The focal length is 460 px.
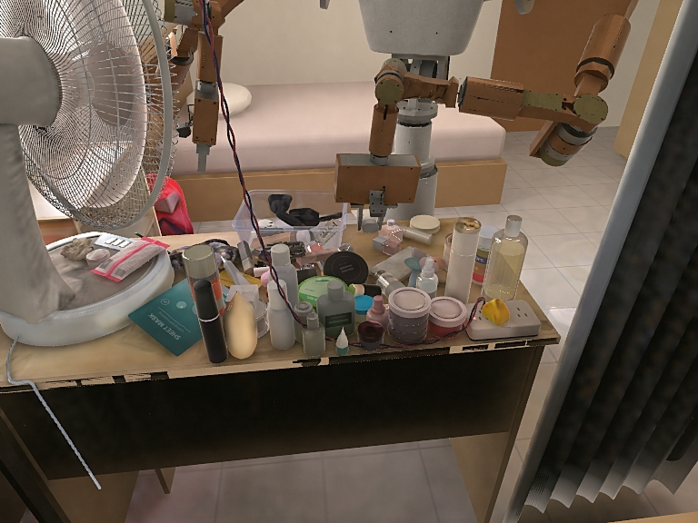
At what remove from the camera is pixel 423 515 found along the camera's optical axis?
4.122 ft

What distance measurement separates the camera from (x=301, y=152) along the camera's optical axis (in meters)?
2.514

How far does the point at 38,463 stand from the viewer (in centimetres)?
87.9

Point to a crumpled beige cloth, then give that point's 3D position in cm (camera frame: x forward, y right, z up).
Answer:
[82, 249], at (91.4, -53.2, 2.4)

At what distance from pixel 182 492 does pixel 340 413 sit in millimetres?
721

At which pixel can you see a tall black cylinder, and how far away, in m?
(218, 343), 0.741 m

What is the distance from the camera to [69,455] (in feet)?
2.875

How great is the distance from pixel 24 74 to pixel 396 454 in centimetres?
129.9

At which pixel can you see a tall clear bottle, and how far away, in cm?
[505, 272], 83.2 cm

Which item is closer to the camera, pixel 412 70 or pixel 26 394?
pixel 26 394

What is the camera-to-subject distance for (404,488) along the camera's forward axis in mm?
1321

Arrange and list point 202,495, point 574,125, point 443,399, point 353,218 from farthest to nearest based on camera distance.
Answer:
1. point 353,218
2. point 202,495
3. point 443,399
4. point 574,125

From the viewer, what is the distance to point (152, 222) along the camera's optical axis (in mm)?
1792

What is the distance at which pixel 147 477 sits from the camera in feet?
4.443

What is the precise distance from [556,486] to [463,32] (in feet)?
3.945

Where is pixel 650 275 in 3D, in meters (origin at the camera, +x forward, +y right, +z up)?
(0.863, 0.568, -0.027)

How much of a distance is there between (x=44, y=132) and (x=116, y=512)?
0.986 m

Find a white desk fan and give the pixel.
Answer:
[45,297]

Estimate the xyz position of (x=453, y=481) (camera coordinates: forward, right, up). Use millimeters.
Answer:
(1336, 303, -643)

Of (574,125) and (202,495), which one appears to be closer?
(574,125)

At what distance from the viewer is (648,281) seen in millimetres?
870
